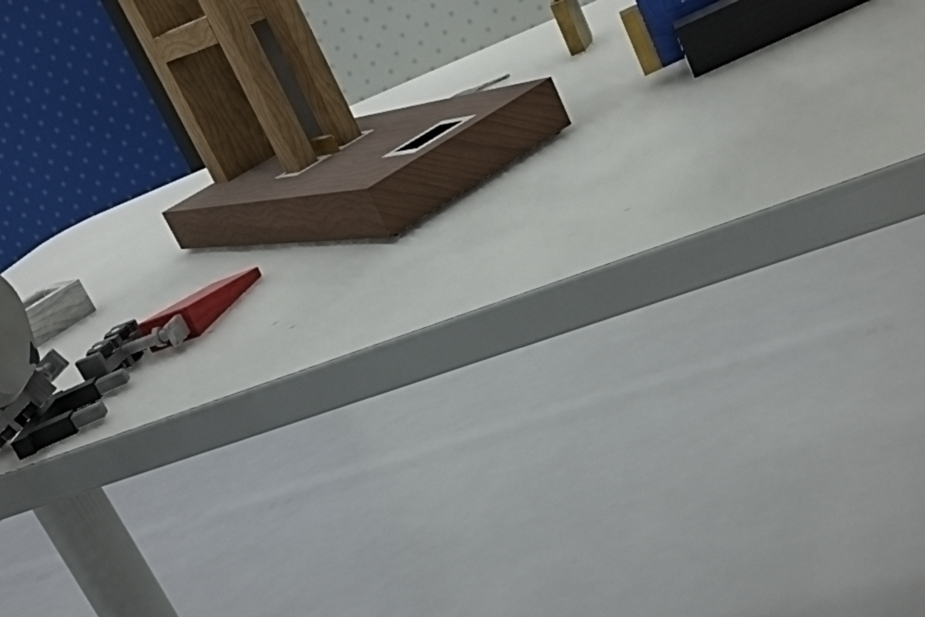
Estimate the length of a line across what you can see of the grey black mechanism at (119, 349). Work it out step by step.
Real size: about 5.0 cm
Endpoints: (77, 370), (182, 318)
Size in pixels = sqrt((182 - 77)^2 + (370 - 318)^2) = 117 px
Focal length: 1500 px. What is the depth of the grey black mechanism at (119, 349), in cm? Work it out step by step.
Distance = focal length * real size / size in pixels = 1500 * 5.0 / 117 = 64.1 cm
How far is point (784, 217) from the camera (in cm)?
46.2
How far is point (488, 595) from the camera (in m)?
1.704
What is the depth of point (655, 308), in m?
2.311
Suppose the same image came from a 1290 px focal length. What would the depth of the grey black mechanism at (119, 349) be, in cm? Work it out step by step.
Distance = focal length * real size / size in pixels = 1290 * 5.0 / 117 = 55.1 cm
